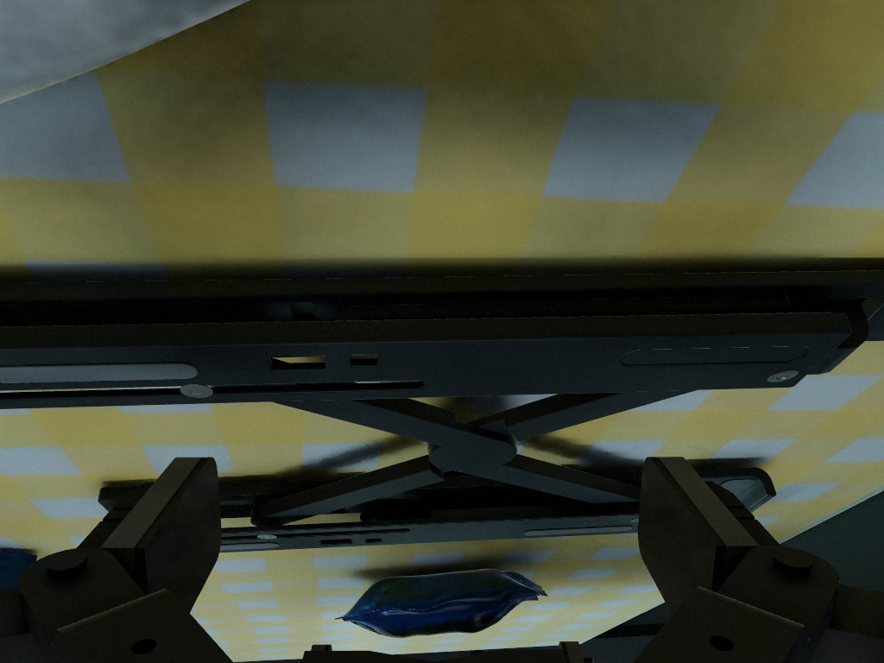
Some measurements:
lateral and vertical TCP move to the surface at <683, 264>: right 6.2 centimeters / up 4.2 centimeters
distance, fingertips to the small blue packet seen at <434, 612>: 29.2 centimeters
wrist-cam gripper alignment to the black laptop stand seen at <618, 331>: right 4.3 centimeters / up 2.9 centimeters
required TCP move to reach the surface at <609, 581>: right 12.5 centimeters / down 21.8 centimeters / forward 30.6 centimeters
end effector advance needed to reach the black laptop stand seen at <618, 331>: 1.8 centimeters
forward end effector travel left to the surface at <683, 264>: 3.4 centimeters
the surface at <830, 388> distance to camera: 24.7 centimeters
